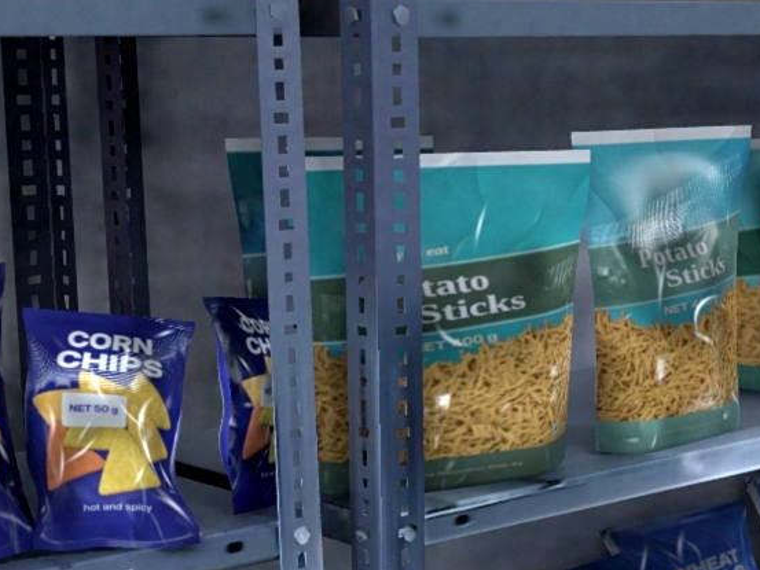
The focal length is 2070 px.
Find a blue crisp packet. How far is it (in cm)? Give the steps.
Pixel: (125, 452)
Edges: (25, 431), (181, 424)
Apparent size = √((181 - 25)² + (431 - 424)²) = 156 px
True size ≈ 10.7 cm
Distance from the camera = focal length × true size / apparent size = 2070 × 10.7 / 156 = 142.0 cm
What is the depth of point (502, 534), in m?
2.22
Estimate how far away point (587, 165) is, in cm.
170.9
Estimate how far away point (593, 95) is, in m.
2.25
